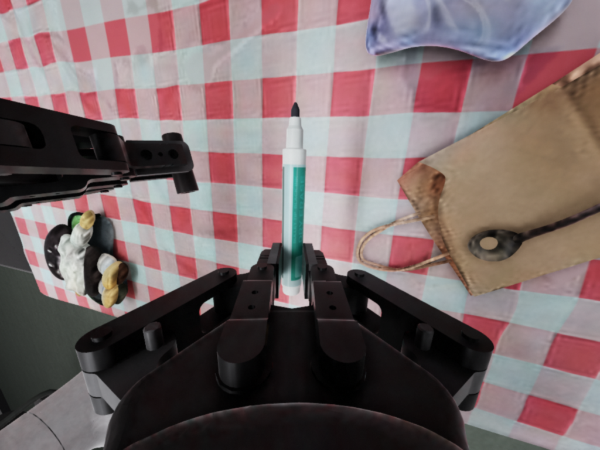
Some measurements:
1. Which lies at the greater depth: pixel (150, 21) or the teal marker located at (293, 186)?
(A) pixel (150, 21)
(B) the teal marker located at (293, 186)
(A)
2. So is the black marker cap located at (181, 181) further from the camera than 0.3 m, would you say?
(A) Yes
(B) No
(B)
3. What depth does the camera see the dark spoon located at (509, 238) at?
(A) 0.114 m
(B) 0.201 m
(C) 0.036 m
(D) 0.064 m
(B)
